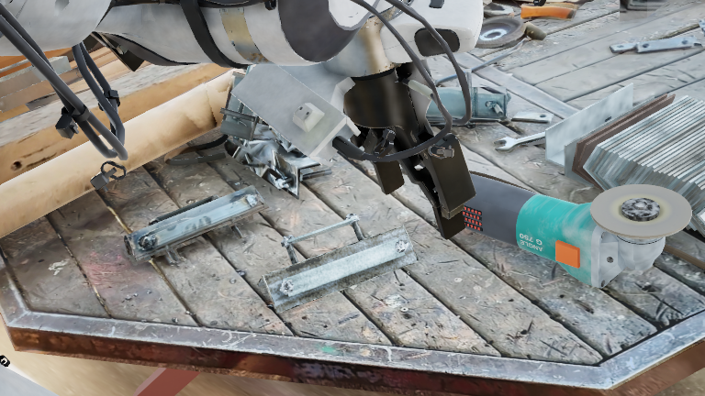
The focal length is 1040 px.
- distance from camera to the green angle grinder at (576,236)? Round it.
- roughly 110 centimetres
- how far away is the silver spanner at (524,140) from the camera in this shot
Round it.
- roughly 141 centimetres
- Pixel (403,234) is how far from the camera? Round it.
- roughly 121 centimetres
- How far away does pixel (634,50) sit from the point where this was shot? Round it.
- roughly 162 centimetres
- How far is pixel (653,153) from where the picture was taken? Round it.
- roughly 123 centimetres
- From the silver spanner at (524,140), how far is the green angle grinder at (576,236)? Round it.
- roughly 33 centimetres
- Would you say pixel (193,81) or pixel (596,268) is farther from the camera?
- pixel (193,81)
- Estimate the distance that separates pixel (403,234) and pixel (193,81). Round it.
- roughly 55 centimetres
